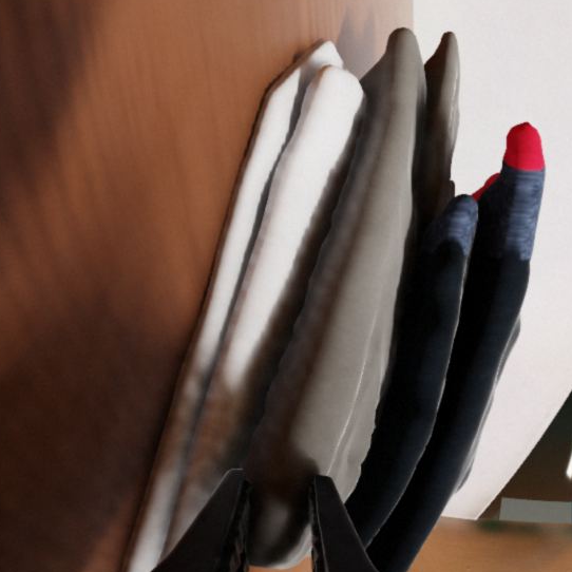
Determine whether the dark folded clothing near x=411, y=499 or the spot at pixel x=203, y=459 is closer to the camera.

spot at pixel x=203, y=459

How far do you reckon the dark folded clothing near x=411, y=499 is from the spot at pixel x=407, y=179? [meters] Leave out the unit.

0.141

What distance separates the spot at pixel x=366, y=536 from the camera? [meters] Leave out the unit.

0.159

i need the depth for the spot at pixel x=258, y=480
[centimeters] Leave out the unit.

9.6

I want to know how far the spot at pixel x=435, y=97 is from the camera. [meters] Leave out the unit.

0.165

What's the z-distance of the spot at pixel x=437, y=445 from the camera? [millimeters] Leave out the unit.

164

